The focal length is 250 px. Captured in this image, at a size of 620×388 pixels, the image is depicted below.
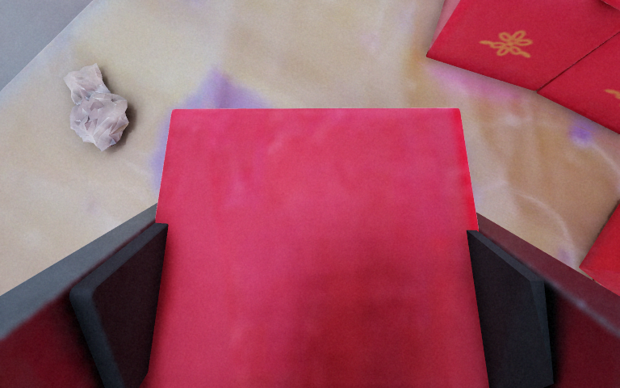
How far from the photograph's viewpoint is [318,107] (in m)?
0.16

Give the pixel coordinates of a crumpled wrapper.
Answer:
(97,122)

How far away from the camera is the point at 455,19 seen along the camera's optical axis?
0.464 ft

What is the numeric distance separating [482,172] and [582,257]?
0.07 m

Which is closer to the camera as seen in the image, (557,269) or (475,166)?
(557,269)

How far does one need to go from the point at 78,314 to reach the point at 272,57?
0.17m

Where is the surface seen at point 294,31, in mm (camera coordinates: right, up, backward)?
(-11, 112, -173)

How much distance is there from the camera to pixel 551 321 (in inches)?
1.36

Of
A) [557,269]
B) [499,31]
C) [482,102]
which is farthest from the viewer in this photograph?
[482,102]

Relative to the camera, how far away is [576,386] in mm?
31

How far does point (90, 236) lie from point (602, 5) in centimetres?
28.1

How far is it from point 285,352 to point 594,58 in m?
0.21

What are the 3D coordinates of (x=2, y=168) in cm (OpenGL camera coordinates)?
(-18.3, 1.5, -14.9)

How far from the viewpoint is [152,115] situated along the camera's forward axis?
0.518 ft

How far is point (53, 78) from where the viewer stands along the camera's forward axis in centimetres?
16.2

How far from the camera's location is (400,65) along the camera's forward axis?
0.17 meters

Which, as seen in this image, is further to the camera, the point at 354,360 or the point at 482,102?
the point at 482,102

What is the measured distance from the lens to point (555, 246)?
0.471 feet
